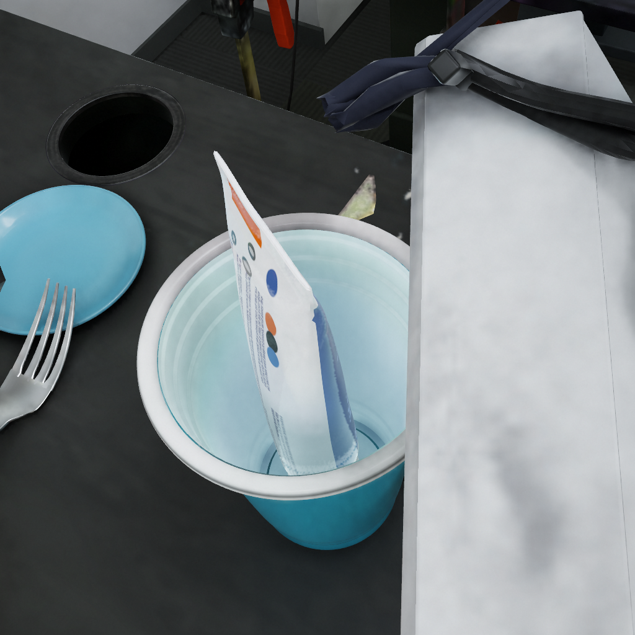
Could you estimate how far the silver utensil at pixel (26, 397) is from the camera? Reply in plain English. Looking through the camera, the silver utensil at pixel (26, 397) is about 367 mm away.
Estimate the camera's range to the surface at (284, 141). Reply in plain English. The camera's distance to the surface at (284, 141) comes out to 448 mm.
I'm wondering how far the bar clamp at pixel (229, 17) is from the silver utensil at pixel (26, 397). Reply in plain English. As the crow flies, the silver utensil at pixel (26, 397) to the bar clamp at pixel (229, 17) is 378 mm.
